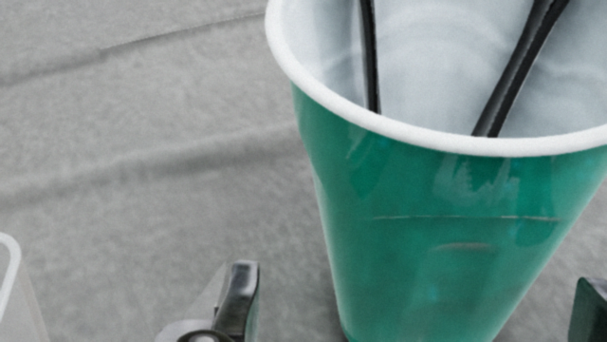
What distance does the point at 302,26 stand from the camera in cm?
16.5

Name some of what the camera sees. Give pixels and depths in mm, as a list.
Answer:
- black plastic utensil (552,9): 157 mm

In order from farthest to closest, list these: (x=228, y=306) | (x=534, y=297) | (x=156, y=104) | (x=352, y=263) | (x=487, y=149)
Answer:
(x=156, y=104) > (x=534, y=297) > (x=352, y=263) > (x=228, y=306) > (x=487, y=149)

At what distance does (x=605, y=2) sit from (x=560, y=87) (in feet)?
0.094

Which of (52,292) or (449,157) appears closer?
(449,157)

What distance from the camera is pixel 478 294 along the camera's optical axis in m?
0.168

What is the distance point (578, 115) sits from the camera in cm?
17.4

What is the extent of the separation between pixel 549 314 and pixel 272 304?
4.04 inches

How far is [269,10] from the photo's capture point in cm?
14.4

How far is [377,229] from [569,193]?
0.044 metres

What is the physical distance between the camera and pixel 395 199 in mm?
134

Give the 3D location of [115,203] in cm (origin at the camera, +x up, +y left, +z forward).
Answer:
(-1.4, 8.3, 26.3)

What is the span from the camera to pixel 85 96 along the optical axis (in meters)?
0.316

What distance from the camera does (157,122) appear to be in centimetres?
30.1

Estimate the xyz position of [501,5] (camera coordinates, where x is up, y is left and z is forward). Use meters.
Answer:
(0.051, -0.061, 0.185)

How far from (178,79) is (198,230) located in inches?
4.26

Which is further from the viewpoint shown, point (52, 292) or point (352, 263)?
point (52, 292)

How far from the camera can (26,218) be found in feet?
0.844
